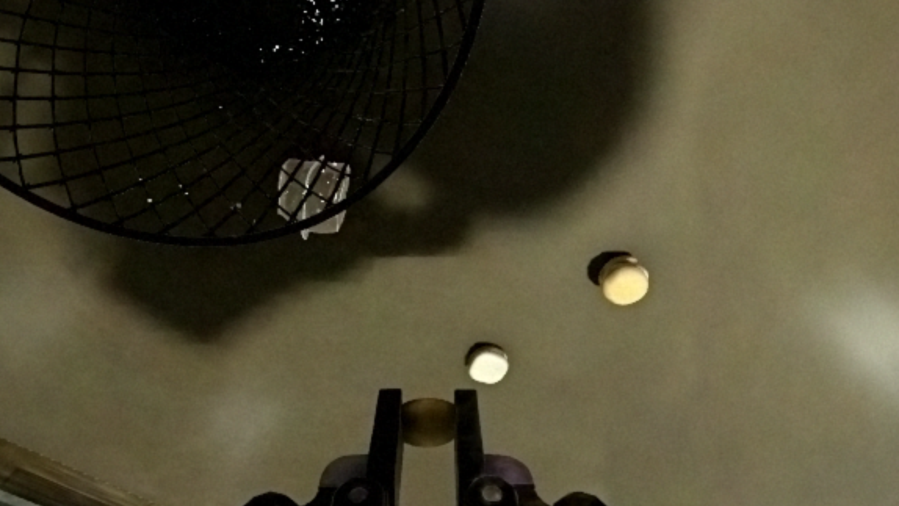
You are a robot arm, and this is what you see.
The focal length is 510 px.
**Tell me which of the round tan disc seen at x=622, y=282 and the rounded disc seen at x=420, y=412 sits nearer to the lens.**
rounded disc

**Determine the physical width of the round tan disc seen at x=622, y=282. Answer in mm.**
23

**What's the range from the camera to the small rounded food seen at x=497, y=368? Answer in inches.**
12.6

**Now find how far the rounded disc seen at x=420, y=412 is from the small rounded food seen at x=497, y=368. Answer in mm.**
174

